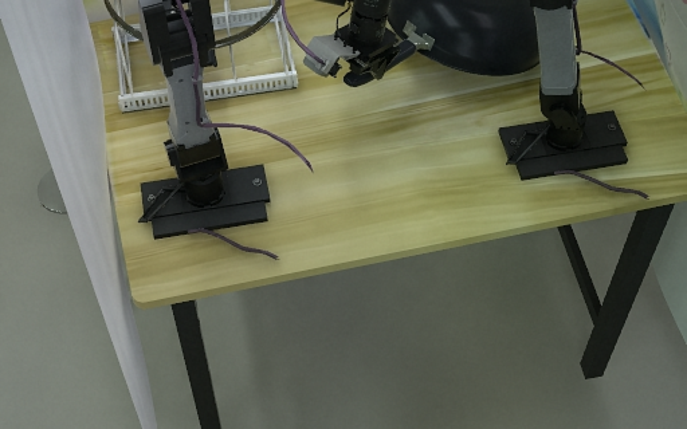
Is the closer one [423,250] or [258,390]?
[423,250]

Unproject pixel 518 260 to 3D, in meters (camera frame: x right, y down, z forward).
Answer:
(0.418, 0.111, 2.688)

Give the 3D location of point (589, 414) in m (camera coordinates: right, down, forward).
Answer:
(0.538, 0.438, 2.459)

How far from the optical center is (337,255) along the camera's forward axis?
5.954 ft

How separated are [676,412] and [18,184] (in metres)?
1.66

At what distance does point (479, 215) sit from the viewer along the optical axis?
73.26 inches

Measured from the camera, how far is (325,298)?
2.63 m

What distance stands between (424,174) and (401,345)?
74.4cm

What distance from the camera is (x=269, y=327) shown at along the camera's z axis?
101.64 inches

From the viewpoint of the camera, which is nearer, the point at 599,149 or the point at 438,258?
the point at 599,149

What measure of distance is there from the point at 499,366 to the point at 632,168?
0.75 meters

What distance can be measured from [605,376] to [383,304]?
52.6cm

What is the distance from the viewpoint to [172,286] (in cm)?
178.1

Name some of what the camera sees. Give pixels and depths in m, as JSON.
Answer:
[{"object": "white wire dish rack", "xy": [287, 75], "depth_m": 1.987}]

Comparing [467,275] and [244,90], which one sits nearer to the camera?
[244,90]

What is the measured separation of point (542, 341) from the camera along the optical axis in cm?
256.3

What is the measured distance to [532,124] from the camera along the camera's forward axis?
195.1 centimetres

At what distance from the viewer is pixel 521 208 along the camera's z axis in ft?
6.13
